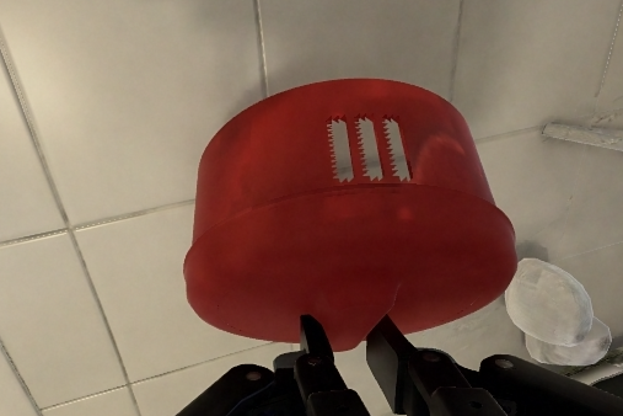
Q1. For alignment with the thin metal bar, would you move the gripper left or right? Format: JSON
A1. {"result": "right"}

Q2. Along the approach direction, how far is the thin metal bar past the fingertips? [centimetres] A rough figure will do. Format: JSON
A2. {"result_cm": 10}

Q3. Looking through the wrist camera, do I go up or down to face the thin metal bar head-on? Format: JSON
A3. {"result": "up"}

